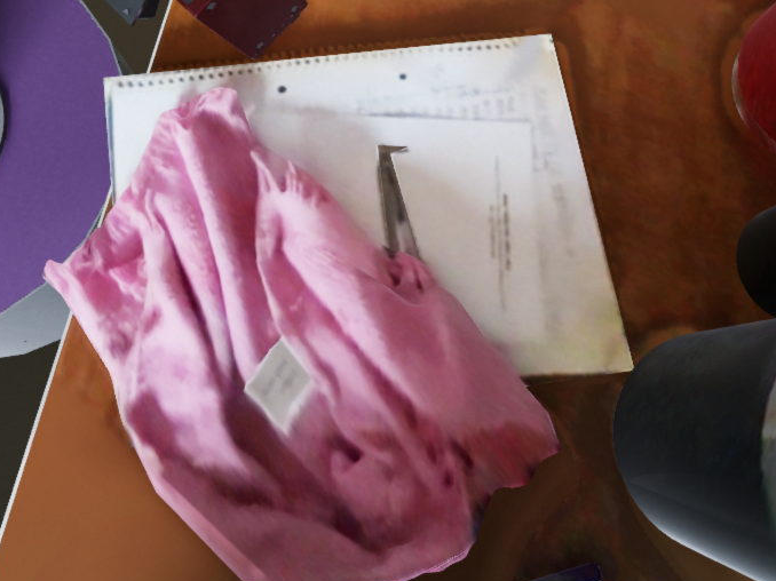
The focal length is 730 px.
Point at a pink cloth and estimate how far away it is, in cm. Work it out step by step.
Pixel: (382, 422)
Endpoints: (117, 200), (464, 558)
Span in the image = sqrt((464 - 117)^2 + (558 - 200)^2) = 499 px
Real span: about 28.3 cm
Distance = focal length * real span / span in the image = 730 * 28.3 / 499 = 41.4 cm
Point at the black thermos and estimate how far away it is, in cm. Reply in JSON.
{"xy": [701, 451], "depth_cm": 31.1}
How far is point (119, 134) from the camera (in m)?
0.46
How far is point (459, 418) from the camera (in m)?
0.39
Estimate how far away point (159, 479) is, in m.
0.40
